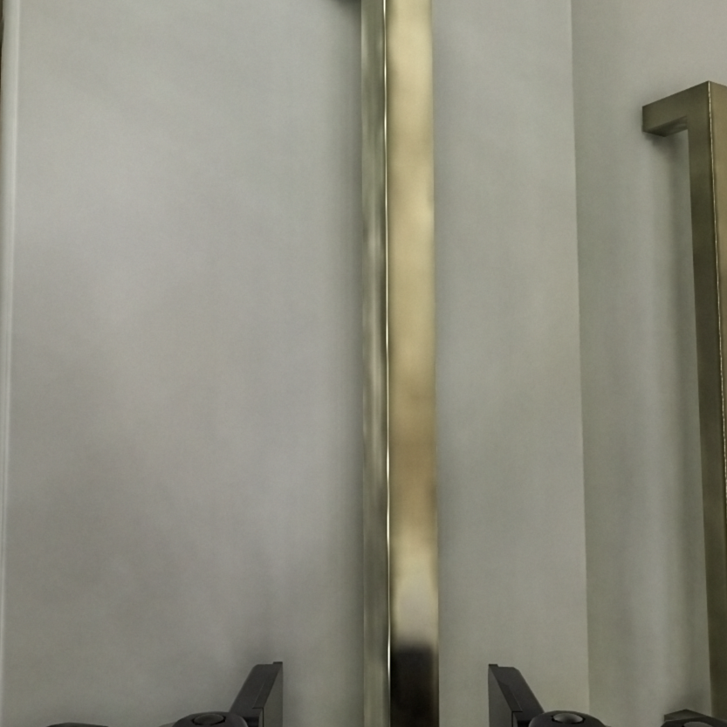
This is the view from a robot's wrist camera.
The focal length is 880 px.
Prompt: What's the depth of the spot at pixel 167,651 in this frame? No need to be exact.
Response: 19 cm.

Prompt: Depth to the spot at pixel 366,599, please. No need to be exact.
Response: 19 cm.

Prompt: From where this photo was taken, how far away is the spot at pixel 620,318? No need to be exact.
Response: 32 cm.

